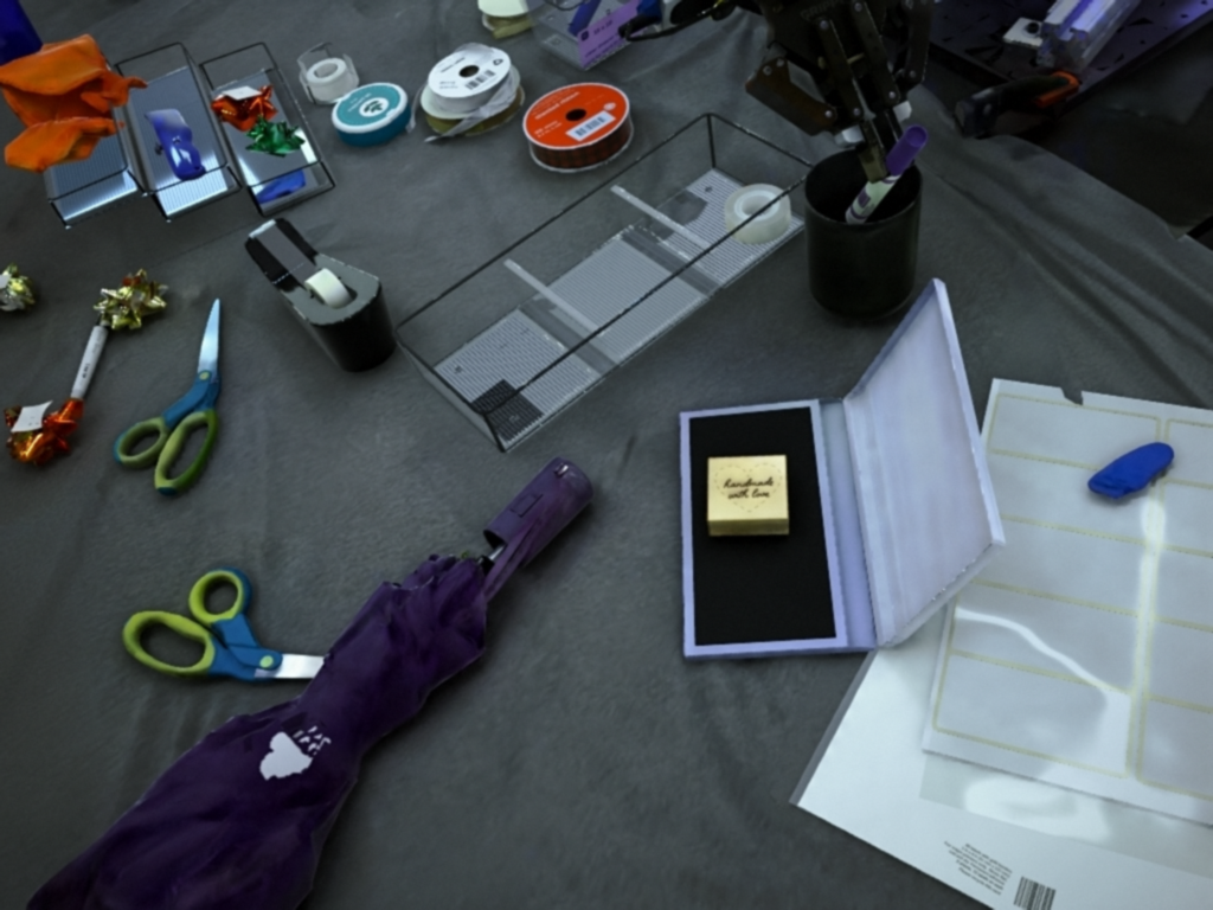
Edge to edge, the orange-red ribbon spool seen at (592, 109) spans 3.7 inches.
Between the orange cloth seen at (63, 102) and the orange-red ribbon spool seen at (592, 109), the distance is 20.2 inches.
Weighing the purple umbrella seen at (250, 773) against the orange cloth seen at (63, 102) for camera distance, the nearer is the purple umbrella.
